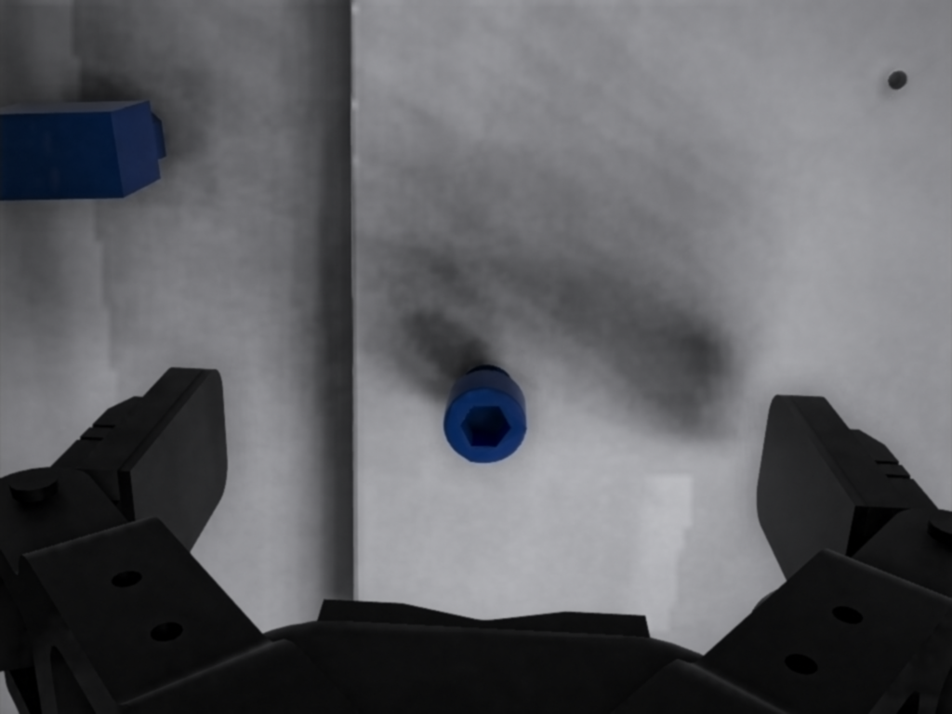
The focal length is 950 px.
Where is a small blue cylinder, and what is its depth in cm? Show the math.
Location: (498, 421)
Edges: (444, 413), (525, 413)
Apparent size = 525 - 444 = 81 px
Physical size ~ 1.2 cm
Distance = focal length * physical size / apparent size = 950 * 1.2 / 81 = 14.1 cm
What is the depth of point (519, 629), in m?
0.09
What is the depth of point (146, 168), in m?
0.15
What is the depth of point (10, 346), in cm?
17.4
